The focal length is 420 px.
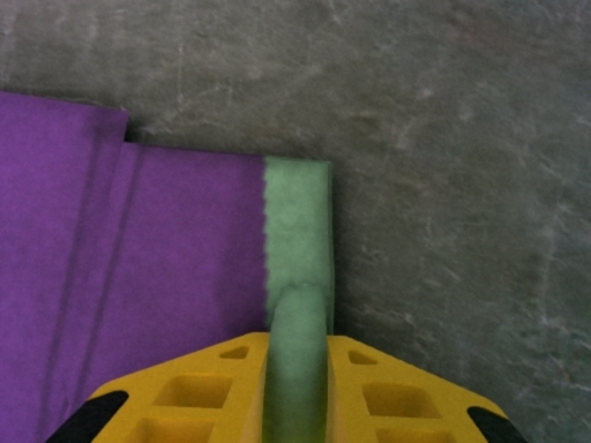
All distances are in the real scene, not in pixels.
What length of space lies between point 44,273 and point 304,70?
3.41 inches

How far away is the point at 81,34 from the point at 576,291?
0.504 ft

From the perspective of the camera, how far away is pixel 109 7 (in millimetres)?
119

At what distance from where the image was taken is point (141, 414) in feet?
0.20

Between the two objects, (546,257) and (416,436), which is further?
(546,257)

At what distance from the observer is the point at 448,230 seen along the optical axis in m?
0.11

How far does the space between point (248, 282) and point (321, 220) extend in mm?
23

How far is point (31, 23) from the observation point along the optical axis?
0.12 metres

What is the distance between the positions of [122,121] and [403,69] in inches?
3.04

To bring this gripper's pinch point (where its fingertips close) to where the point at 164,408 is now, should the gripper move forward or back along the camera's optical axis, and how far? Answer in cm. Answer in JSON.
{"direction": "back", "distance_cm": 3.5}

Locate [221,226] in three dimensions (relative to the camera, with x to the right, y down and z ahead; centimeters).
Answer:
(-1.9, 0.1, 10.4)

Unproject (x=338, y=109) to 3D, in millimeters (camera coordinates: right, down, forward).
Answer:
(12, -31, 115)

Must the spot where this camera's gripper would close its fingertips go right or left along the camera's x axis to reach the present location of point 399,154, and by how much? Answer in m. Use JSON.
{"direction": "right", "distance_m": 0.028}

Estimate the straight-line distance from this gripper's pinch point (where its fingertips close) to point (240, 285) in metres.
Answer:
0.02

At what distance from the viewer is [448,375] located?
0.358 feet

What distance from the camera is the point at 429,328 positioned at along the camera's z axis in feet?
0.36

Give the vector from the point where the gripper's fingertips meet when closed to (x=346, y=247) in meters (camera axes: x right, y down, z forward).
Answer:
(0.013, -0.023, 0.015)

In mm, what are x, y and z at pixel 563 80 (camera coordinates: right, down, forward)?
(74, -39, 114)

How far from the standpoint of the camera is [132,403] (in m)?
0.06

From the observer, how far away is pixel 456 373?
0.11 m

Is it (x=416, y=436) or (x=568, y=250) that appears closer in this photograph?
(x=416, y=436)

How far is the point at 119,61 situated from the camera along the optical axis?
0.12 meters

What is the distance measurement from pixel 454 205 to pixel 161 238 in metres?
0.08

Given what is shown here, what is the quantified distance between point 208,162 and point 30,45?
0.215 ft
